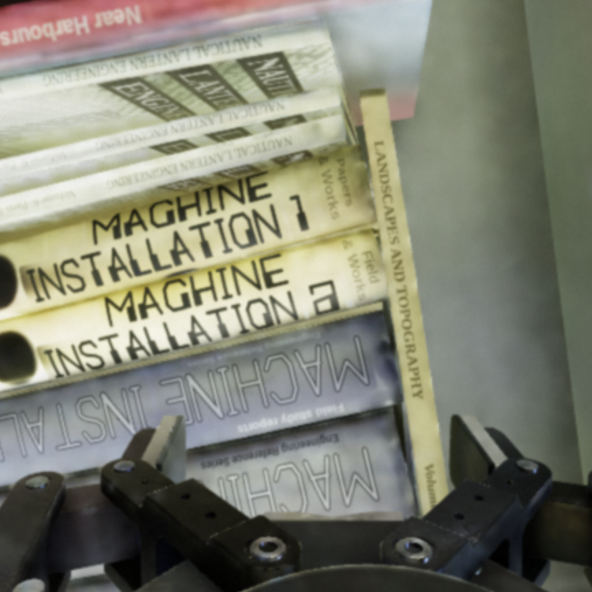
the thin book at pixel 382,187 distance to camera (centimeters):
18.2
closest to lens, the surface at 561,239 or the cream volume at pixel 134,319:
cream volume at pixel 134,319
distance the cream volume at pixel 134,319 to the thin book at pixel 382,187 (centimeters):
10.9
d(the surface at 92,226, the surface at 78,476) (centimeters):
10.0
